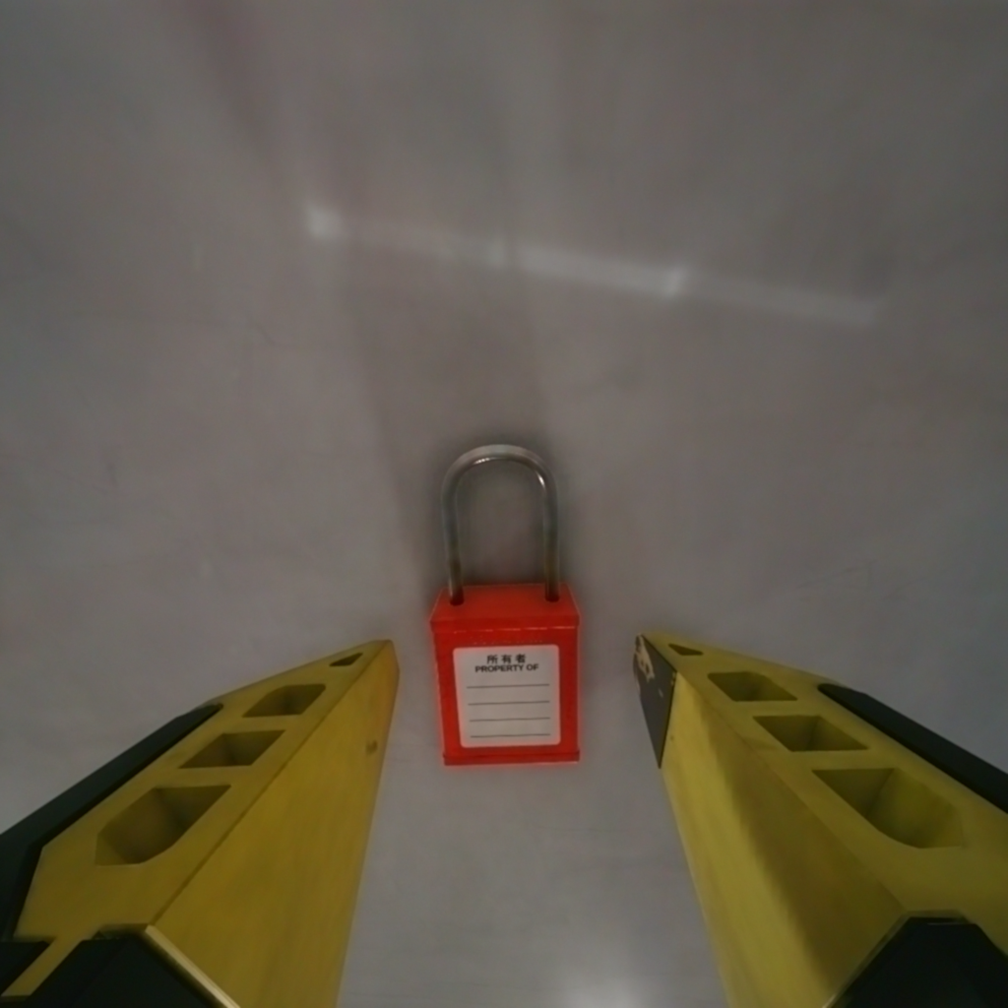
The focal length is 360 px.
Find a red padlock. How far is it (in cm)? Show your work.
Pixel: (498, 711)
Endpoints: (499, 444), (508, 764)
Span in pixels = √((508 - 499)² + (764 - 444)²) = 320 px
Real span ≈ 8.7 cm
Distance from the camera = focal length × real span / span in pixels = 360 × 8.7 / 320 = 9.8 cm
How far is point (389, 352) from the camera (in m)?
0.096
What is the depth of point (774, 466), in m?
0.102
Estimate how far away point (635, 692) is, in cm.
11.8
